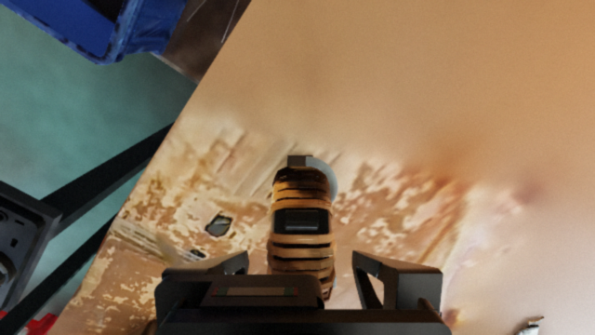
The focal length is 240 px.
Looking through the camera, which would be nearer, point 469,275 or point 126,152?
point 469,275

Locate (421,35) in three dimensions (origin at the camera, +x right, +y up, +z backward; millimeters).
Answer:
(102, 108, -200)

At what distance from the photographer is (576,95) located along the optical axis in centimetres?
22.1

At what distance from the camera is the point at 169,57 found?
754 millimetres

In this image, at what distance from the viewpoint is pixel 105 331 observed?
14.76 inches

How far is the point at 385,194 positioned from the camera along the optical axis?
0.266 m

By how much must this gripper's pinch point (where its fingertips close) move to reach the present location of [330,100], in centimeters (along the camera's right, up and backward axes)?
(2.8, 13.0, -3.7)

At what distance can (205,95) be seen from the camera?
0.724 ft

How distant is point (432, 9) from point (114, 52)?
599 millimetres

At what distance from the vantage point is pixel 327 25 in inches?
7.75

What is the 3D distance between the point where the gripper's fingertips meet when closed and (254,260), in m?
0.144

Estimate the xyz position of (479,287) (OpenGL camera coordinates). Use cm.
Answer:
(24.6, -16.2, -33.1)

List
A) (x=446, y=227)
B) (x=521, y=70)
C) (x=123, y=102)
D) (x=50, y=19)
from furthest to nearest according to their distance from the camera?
(x=123, y=102), (x=50, y=19), (x=446, y=227), (x=521, y=70)

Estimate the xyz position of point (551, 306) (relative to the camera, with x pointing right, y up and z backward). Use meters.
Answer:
(0.363, -0.198, -0.349)

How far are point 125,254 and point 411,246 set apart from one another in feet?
1.161

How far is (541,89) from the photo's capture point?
219 millimetres

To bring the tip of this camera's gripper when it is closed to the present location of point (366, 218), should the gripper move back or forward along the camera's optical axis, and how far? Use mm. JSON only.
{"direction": "forward", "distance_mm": 94}

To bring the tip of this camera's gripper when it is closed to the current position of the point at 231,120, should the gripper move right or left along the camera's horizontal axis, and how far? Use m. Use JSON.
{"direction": "left", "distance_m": 0.065}

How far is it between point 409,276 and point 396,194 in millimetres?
169

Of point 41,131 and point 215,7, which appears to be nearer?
point 215,7

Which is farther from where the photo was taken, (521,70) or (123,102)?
(123,102)

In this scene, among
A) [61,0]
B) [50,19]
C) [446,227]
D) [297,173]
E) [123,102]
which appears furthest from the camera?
[123,102]

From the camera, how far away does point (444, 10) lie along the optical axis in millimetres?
192

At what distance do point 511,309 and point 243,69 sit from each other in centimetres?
47.9

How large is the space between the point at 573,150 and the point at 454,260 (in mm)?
168

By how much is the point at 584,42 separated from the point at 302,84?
23.5 centimetres

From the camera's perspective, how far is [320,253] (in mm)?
153
